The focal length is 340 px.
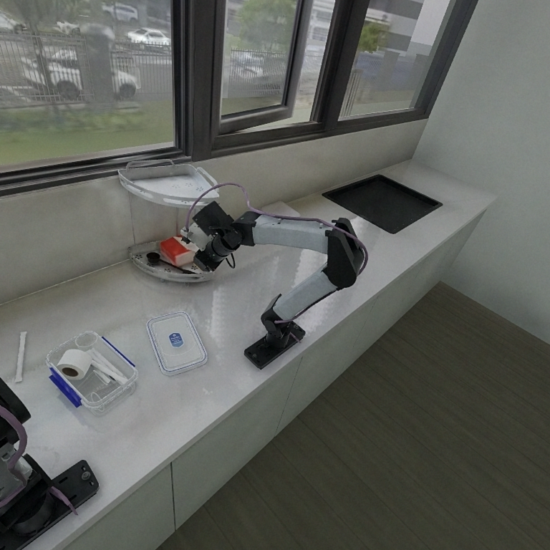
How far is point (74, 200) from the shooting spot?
94.1 cm

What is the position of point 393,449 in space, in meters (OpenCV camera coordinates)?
(0.578, 0.850, 1.649)

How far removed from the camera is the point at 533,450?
1.773 metres

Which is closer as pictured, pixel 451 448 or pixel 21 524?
pixel 21 524

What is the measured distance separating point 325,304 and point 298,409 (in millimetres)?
642

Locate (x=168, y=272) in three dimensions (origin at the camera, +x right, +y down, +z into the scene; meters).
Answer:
(-0.342, -0.008, 1.090)

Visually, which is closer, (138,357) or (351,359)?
(138,357)

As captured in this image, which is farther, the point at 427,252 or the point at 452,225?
the point at 452,225

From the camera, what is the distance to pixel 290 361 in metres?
0.967

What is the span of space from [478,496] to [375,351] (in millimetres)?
840

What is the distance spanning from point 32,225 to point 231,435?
2.720ft

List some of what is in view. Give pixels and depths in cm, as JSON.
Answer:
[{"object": "clear container lid", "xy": [167, 331], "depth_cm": 96.1}, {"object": "red tissue pack", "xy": [178, 251], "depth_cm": 115.9}, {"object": "clear plastic container", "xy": [66, 389], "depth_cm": 75.1}, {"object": "clear plastic cup", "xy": [87, 341], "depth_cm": 85.2}, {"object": "white roll", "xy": [81, 362], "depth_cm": 79.2}, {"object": "white corner shelf", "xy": [162, 187], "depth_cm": 101.3}]

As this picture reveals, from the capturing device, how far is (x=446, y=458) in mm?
1658

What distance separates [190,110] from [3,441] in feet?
3.222

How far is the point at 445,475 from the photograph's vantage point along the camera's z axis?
5.231 ft

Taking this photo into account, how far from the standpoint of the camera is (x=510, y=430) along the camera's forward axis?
1.840 metres

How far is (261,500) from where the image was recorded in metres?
1.390

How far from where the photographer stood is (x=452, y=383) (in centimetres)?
202.5
